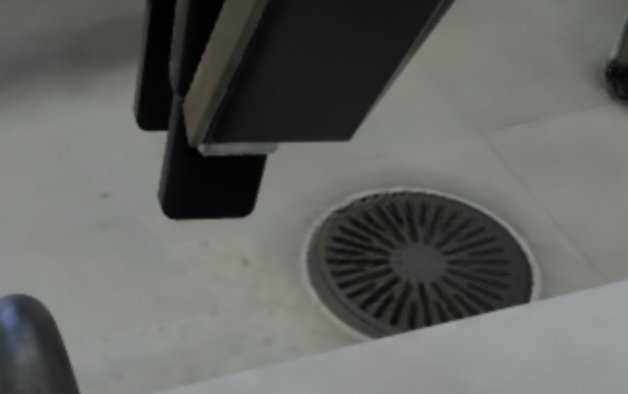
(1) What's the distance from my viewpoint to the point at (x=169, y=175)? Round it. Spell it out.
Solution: twenty-five centimetres
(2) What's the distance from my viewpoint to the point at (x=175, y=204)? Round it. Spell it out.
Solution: twenty-five centimetres
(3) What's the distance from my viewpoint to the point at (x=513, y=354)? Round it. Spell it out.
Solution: forty-nine centimetres
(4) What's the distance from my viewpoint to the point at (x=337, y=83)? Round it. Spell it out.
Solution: nineteen centimetres
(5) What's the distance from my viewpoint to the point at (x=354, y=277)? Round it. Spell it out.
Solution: one hundred fifteen centimetres
